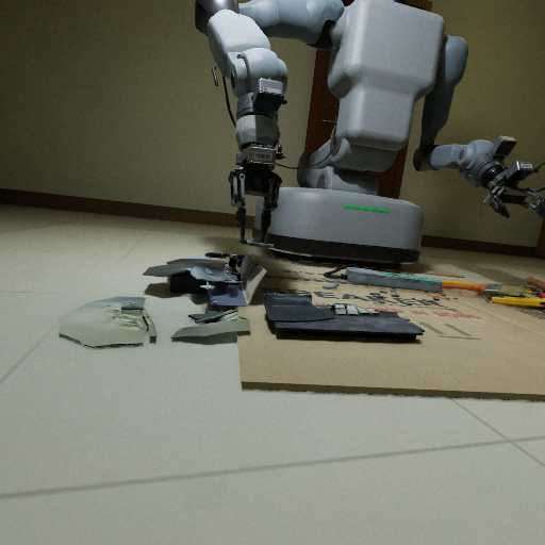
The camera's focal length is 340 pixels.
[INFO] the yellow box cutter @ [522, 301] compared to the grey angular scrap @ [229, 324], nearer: grey angular scrap
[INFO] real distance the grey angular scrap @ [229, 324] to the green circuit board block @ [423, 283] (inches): 23
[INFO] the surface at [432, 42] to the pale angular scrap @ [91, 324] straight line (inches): 45
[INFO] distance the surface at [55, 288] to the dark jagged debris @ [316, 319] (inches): 16
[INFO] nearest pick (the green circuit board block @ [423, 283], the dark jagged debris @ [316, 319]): dark jagged debris
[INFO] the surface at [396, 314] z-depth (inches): 21
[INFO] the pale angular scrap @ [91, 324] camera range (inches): 15
